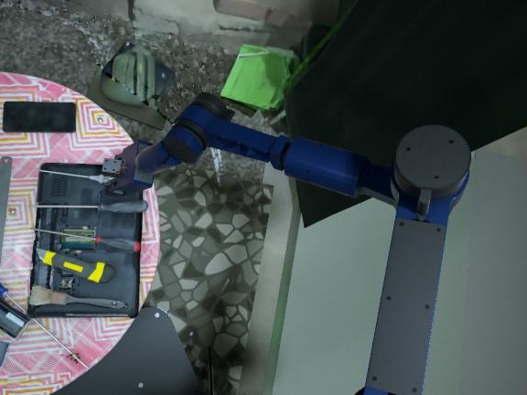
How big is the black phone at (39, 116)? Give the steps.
Actual size ≈ 16.0 cm
Edges: (2, 116), (75, 117)
Apparent size = √((75 - 2)² + (117 - 116)²) = 73 px
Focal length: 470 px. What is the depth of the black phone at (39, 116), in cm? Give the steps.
Depth = focal length × actual size / apparent size = 470 × 16.0 / 73 = 103.0 cm
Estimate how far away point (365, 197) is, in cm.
119.5
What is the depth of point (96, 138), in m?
1.093
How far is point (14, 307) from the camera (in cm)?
98.4
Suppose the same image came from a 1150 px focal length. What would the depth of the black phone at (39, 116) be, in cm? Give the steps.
Depth = focal length × actual size / apparent size = 1150 × 16.0 / 73 = 252.1 cm
